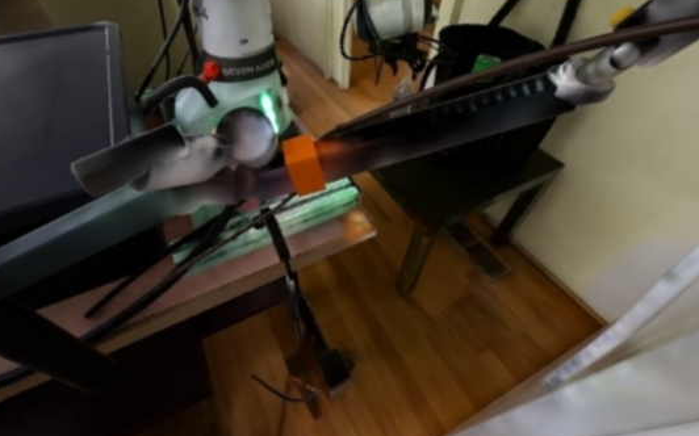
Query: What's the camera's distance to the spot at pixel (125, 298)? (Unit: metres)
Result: approximately 0.378 m
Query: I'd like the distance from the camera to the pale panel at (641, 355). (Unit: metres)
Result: approximately 0.321 m
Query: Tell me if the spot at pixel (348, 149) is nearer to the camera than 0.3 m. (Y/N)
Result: Y
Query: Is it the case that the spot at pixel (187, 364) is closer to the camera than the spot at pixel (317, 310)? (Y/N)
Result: Y
